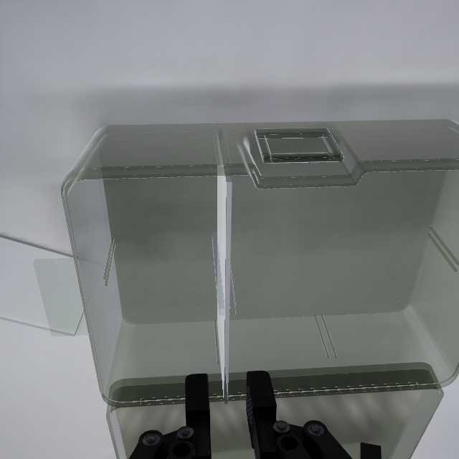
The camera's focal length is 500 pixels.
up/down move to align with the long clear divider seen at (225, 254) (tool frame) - 4.9 cm up
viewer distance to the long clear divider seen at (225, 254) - 17.1 cm
